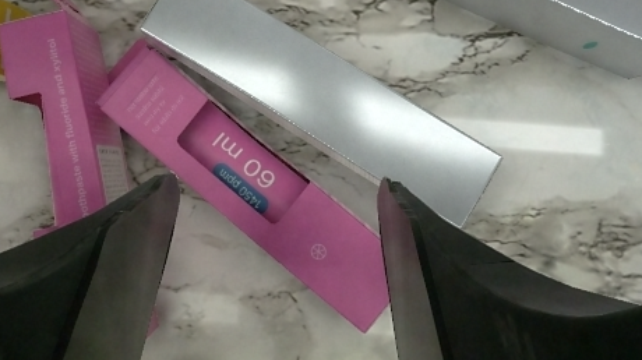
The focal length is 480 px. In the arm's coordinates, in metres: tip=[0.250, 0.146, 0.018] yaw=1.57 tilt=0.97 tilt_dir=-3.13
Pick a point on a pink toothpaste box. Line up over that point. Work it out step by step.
Pink toothpaste box: pixel (162, 101)
Spot straight below the gripper: (291, 168)
Error right in the image ~ -0.059 m
Error up in the image ~ 0.030 m
Image right, in the arm's axes = (cos(yaw), sin(yaw)) = (cos(1.57), sin(1.57)) = (0.001, 1.000)
Image up, in the arm's axes = (-sin(yaw), cos(yaw)) = (-1.000, 0.001)
Move = error right * image right + error up * image up = -0.059 * (0.001, 1.000) + 0.030 * (-1.000, 0.001) = (-0.030, -0.059) m
New position = tip + move = (0.250, 0.146) + (-0.030, -0.059) = (0.220, 0.087) m
Distance to move = sqrt((-0.030)**2 + (-0.059)**2) = 0.066 m
Lined up before moving (within 0.02 m)? 0.066 >= 0.02, so no
